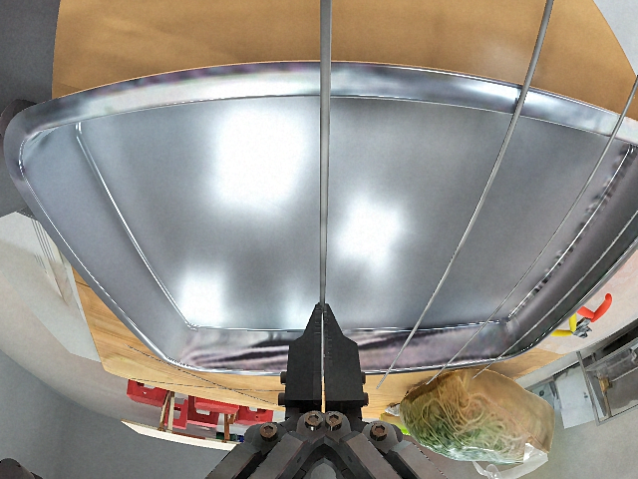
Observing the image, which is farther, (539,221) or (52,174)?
(539,221)

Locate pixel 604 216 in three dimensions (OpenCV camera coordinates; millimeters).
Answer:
(217, -18, 178)

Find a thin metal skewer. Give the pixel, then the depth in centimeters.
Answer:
(324, 155), 8.5 centimeters

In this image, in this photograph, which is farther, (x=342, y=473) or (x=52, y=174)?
(x=52, y=174)

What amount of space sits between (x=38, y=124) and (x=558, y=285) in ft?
1.228

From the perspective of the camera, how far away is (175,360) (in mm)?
287

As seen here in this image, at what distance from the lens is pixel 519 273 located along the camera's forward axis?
0.813ft

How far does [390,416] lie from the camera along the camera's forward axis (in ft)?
2.218

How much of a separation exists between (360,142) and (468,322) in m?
0.253

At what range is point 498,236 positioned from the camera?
20.9 cm

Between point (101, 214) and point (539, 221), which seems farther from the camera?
point (539, 221)

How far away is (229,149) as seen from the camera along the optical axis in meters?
0.158

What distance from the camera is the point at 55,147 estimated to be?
0.418 ft

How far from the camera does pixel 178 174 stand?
0.552 feet

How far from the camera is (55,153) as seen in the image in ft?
0.422

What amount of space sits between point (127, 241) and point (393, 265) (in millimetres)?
196

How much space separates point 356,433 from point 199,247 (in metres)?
0.175

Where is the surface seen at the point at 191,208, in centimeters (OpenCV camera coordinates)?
(-7.8, -1.9, 18.8)
